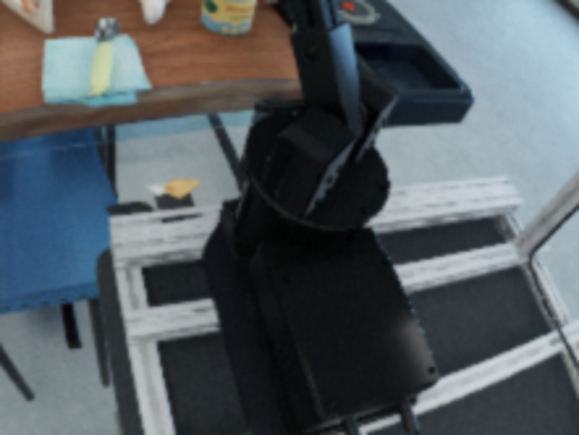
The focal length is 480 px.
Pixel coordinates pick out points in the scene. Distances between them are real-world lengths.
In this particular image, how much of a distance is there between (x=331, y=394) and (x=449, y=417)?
19.7 cm

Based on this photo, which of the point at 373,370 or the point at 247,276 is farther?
the point at 247,276

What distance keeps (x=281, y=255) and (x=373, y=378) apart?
0.10m

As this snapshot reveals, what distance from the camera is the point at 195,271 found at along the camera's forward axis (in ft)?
1.31

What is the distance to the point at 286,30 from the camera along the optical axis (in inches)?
24.33

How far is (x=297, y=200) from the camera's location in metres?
0.27

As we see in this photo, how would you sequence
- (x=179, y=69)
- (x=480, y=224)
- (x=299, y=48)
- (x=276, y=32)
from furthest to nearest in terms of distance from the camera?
(x=276, y=32)
(x=480, y=224)
(x=179, y=69)
(x=299, y=48)

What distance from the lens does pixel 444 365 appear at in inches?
16.42

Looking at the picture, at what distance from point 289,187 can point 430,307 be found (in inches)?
10.08

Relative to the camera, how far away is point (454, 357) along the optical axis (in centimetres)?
42.6

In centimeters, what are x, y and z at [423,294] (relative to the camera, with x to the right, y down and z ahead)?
(13.4, 7.3, 45.8)

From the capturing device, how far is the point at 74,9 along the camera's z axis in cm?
53.9

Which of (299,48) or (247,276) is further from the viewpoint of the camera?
(247,276)

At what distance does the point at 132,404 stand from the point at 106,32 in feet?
1.36

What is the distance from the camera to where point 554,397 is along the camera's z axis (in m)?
0.43

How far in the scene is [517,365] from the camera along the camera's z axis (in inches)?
15.44

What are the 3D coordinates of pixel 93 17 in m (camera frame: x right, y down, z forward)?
(-0.237, -0.261, 0.535)

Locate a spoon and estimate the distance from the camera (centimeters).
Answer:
[106, 27], 50.4 centimeters
